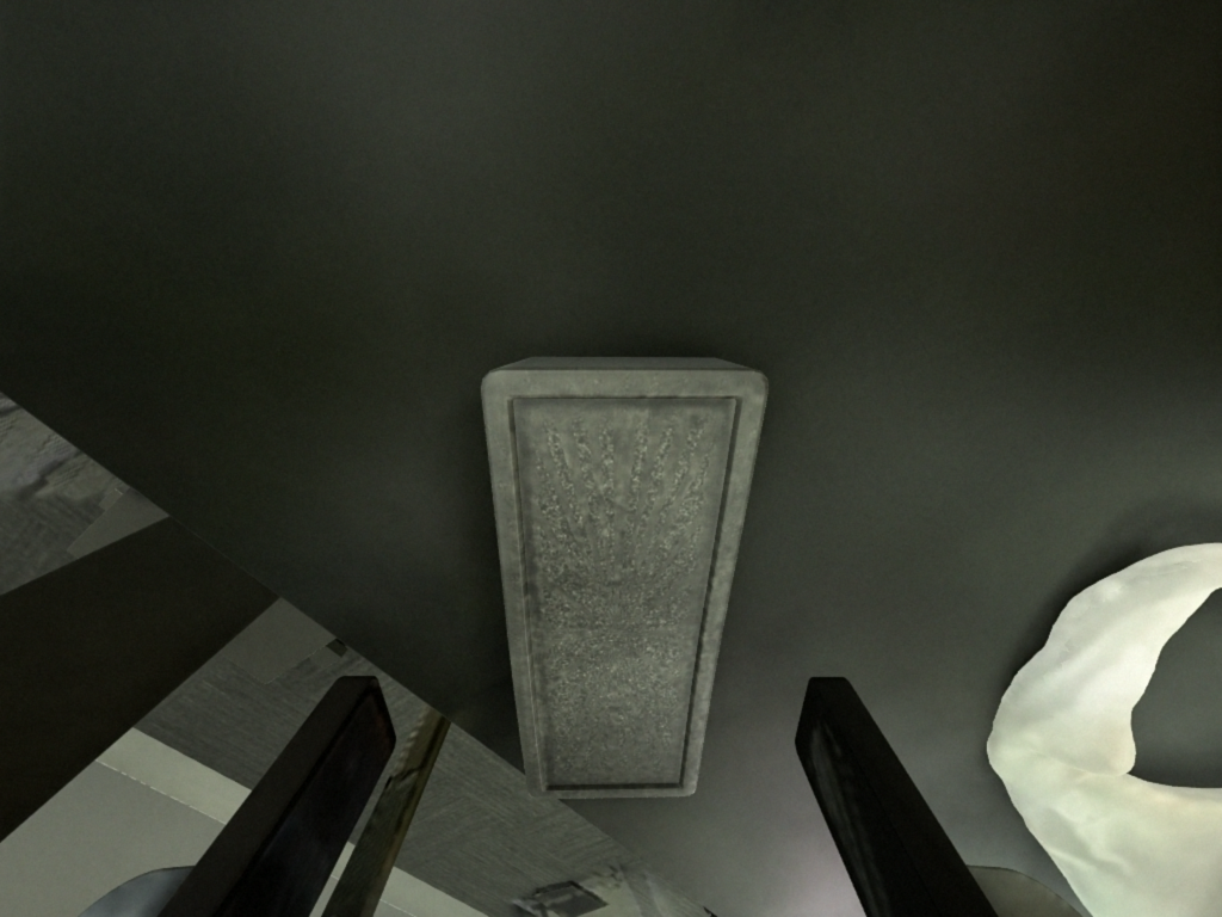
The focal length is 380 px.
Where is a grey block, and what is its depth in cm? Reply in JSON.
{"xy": [611, 671], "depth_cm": 9.2}
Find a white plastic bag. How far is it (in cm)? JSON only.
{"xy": [1071, 800], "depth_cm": 14.0}
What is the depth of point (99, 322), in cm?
8.9
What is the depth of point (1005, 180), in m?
0.077
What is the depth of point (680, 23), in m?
0.069
